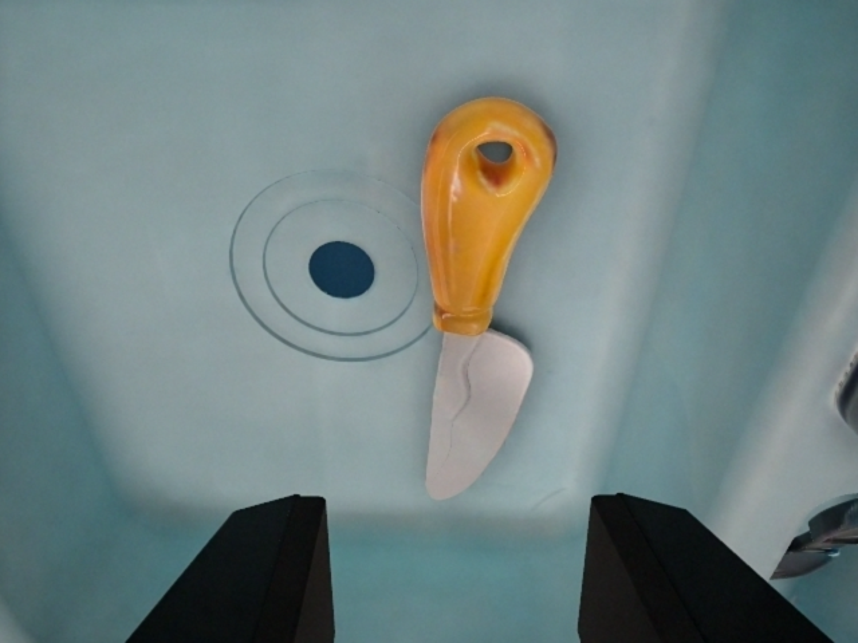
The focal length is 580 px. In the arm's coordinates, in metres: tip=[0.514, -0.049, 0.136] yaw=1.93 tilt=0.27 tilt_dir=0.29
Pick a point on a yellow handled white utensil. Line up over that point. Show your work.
Yellow handled white utensil: at (480, 236)
Spot straight below the gripper: (451, 290)
Offset right in the image ≈ 0.007 m
Offset up in the image ≈ 0.015 m
Image right, in the arm's axes = (cos(yaw), sin(yaw)) = (cos(1.93), sin(1.93)) = (-0.352, 0.936)
Image up, in the arm's axes = (-sin(yaw), cos(yaw)) = (-0.936, -0.352)
Move = offset right * image right + offset up * image up = 0.007 * (-0.352, 0.936) + 0.015 * (-0.936, -0.352) = (-0.017, 0.001) m
Goal = tip + move = (0.514, -0.049) + (-0.017, 0.001) = (0.497, -0.048) m
Distance to move = sqrt((-0.017)^2 + 0.001^2) = 0.017 m
Lined up before the move (within 0.02 m)? 0.017 < 0.02, so yes
